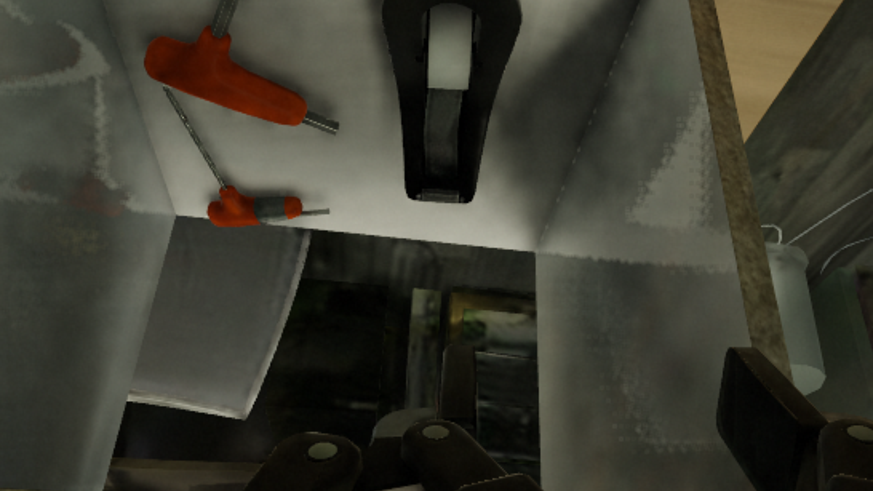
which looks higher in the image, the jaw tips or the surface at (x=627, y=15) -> the surface at (x=627, y=15)
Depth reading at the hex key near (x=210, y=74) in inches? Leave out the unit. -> 16.3
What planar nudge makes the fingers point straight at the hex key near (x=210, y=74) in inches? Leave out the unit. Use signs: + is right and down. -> -6.9, -2.1
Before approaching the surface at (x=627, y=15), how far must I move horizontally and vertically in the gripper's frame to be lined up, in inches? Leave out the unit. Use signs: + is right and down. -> 2.3, -3.3
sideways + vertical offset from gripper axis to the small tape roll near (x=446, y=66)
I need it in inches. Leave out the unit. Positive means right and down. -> -1.5, -2.3
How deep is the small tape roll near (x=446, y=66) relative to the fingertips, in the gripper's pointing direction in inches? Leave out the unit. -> 8.3
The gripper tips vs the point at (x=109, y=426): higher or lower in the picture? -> higher
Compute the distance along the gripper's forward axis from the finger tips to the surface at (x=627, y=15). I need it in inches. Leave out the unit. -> 10.7
